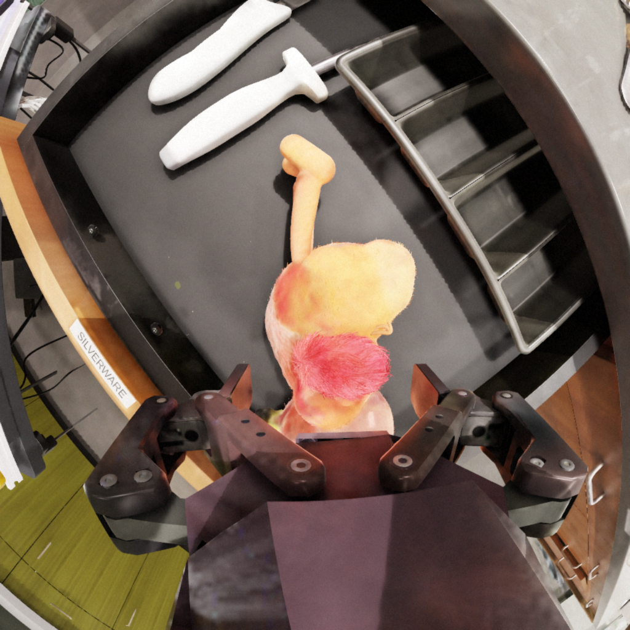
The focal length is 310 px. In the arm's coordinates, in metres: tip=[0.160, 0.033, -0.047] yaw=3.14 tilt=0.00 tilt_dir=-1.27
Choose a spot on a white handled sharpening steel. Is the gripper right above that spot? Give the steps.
White handled sharpening steel: at (241, 113)
Going straight down, the gripper lands at: (330, 370)
Gap right in the image ≈ -0.060 m
Gap up in the image ≈ 0.169 m
Image right, in the arm's axes = (cos(yaw), sin(yaw)) = (cos(3.14), sin(3.14)) = (-1.000, 0.002)
Image up, in the arm's axes = (-sin(yaw), cos(yaw)) = (-0.002, -1.000)
Move = gap right × image right + gap up × image up = -0.060 × (-1.000, 0.002) + 0.169 × (-0.002, -1.000) = (0.060, -0.169) m
Goal = tip + move = (0.160, 0.033) + (0.060, -0.169) = (0.220, -0.136) m
Length of the move = √(0.060² + (-0.169)²) = 0.179 m
Lined up (within 0.02 m)? 0.179 ≥ 0.02, so no
